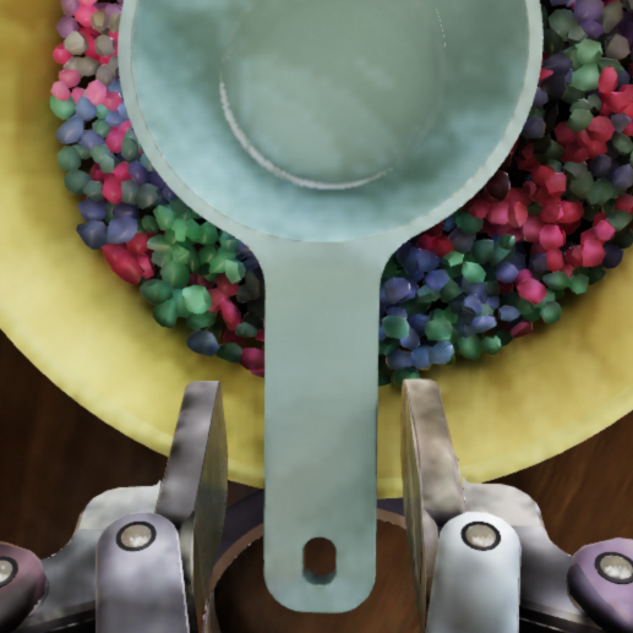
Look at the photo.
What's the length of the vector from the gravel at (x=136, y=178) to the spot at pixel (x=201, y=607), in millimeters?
~100 mm
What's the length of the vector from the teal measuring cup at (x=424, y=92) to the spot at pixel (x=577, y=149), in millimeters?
~37 mm
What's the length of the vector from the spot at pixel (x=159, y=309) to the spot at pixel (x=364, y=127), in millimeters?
~63 mm
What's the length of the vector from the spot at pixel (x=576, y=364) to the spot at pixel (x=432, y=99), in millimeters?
~68 mm
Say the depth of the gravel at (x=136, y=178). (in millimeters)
~197 mm
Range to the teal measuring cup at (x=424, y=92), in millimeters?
~199 mm
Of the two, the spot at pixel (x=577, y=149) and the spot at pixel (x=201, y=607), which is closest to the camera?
the spot at pixel (x=201, y=607)
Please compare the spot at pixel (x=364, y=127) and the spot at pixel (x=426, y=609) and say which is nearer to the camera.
the spot at pixel (x=426, y=609)
